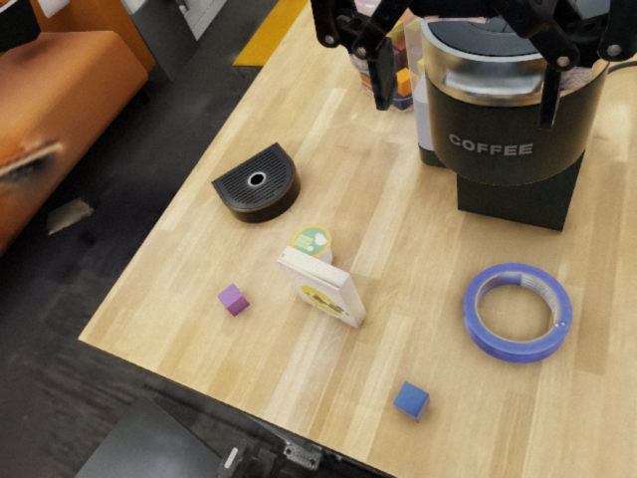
Could you estimate how far the blue tape roll near (485, 280) is from the camera?
488 mm
Which has the larger distance to the camera, the purple cube near (229, 300) or the white box near (345, 304)?
the purple cube
I need to know which is nearer the camera, the blue cube near (417, 397) or the drip tray near (253, 193).
the blue cube
How much distance lies between the purple cube near (229, 300) and the blue cube near (417, 397), point to point?
253 mm
distance camera the point at (463, 373)
465 mm
Which is nearer to the camera, would you say: the point at (341, 123) or the point at (610, 267)?
the point at (610, 267)
